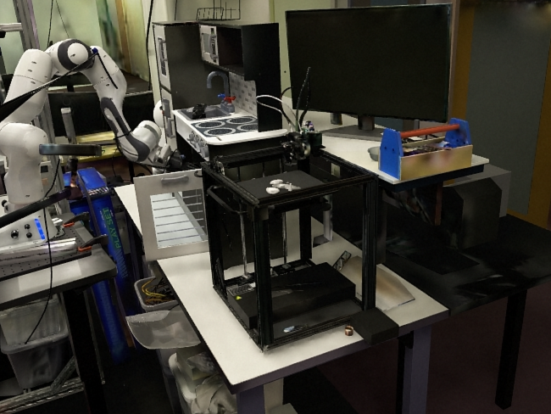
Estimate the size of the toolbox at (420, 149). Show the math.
Actual size ≈ 26.8 cm
Edges: (378, 156), (471, 142)
Apparent size = √((471 - 378)² + (156 - 142)²) = 94 px
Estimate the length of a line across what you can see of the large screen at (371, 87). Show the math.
Actual size ≈ 45.8 cm
Edges: (368, 6), (374, 140)
Apparent size = √((374 - 368)² + (140 - 6)²) = 134 px
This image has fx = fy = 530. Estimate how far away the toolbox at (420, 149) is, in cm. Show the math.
Depth = focal length × actual size / apparent size = 530 × 26.8 / 94 = 151.1 cm
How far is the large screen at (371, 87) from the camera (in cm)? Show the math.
Depth = focal length × actual size / apparent size = 530 × 45.8 / 134 = 181.1 cm
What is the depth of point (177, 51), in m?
2.301
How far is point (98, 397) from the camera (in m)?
2.032
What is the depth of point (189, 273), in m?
2.023
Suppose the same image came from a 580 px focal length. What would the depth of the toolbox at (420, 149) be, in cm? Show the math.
Depth = focal length × actual size / apparent size = 580 × 26.8 / 94 = 165.4 cm
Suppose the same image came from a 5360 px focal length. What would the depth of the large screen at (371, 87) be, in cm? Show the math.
Depth = focal length × actual size / apparent size = 5360 × 45.8 / 134 = 1832.0 cm
